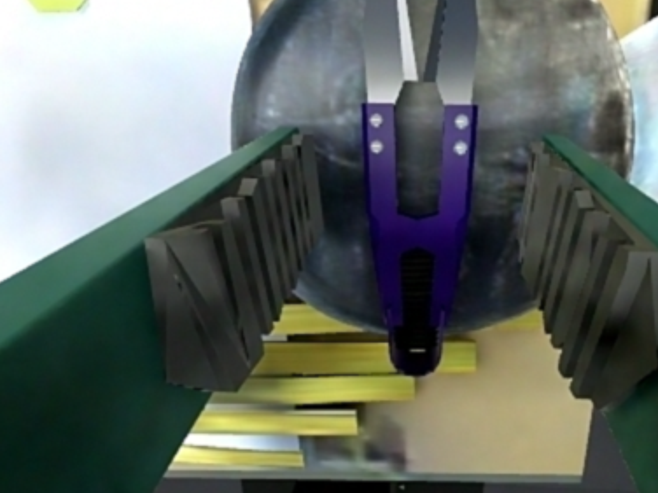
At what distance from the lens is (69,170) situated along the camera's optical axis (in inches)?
7.31

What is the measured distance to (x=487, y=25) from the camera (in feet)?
0.22

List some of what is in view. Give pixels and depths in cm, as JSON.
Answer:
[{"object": "small purple thread snips", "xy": [405, 261], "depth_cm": 8.5}, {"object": "yellow strap", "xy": [256, 423], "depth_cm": 20.2}]

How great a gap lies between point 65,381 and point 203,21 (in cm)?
15.0

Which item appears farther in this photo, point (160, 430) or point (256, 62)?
point (256, 62)

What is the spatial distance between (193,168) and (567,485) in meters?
1.44

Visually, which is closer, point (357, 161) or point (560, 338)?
point (560, 338)

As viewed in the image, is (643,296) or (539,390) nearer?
(643,296)

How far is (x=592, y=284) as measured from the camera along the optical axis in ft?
0.12

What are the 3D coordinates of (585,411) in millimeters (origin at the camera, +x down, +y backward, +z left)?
(84, -158, -132)

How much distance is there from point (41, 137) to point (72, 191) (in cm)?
2.4

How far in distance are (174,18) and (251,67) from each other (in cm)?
8.7

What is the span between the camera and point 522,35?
0.07 metres

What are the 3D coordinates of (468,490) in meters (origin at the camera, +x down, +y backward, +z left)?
(0.457, -0.662, -0.281)

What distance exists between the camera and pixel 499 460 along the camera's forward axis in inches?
7.13

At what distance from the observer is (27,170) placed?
0.628ft

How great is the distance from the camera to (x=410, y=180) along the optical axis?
0.274 feet

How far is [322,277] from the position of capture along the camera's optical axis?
0.10 metres
